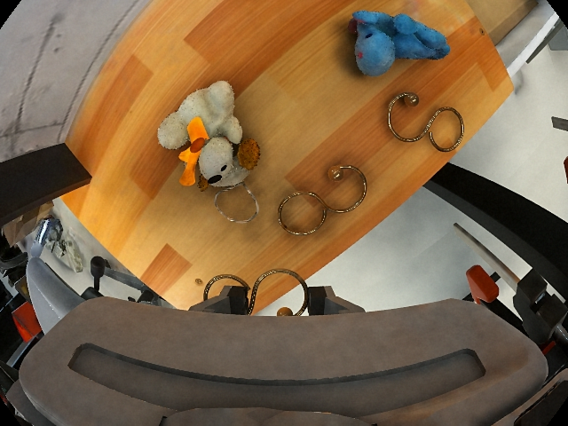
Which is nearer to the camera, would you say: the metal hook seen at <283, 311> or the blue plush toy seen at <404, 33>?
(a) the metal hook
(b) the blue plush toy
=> b
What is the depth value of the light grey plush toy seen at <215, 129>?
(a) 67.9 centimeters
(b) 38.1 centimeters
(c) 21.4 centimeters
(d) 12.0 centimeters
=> d
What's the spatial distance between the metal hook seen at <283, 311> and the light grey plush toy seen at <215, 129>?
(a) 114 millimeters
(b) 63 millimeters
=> a
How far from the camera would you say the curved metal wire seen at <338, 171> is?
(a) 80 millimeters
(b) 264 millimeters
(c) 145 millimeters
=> c
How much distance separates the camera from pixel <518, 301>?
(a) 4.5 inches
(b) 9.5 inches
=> a
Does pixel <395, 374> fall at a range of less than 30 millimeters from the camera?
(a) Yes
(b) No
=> b
